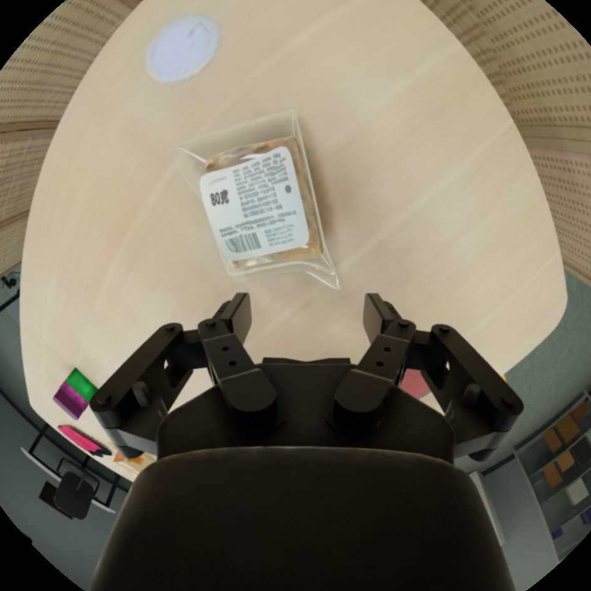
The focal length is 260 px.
(1) What's the range from the camera to the point at (43, 167)?
Solution: About 18.3 cm.
(2) how far the bread at (267, 179) from the point at (114, 293)
Solution: About 24.3 cm.
(3) Compute the depth of the point at (89, 235) in camera coordinates.
Solution: About 22.9 cm.
(4) Which of these is closer to the viewer: the point at (481, 226) or the bread at (267, 179)?
Solution: The bread at (267, 179).
(5) distance from the point at (89, 235) to the white round disc at (187, 43)?
Solution: About 22.9 cm.
(6) What's the range from the camera to the purple toy block at (67, 393)?
Solution: About 31.0 cm.
(7) Calculate the distance from the point at (43, 167) to the purple toy block at (67, 393).
Solution: About 36.7 cm.
(8) the white round disc at (187, 43) further than 7 cm from cam
Answer yes or no.
Solution: Yes.
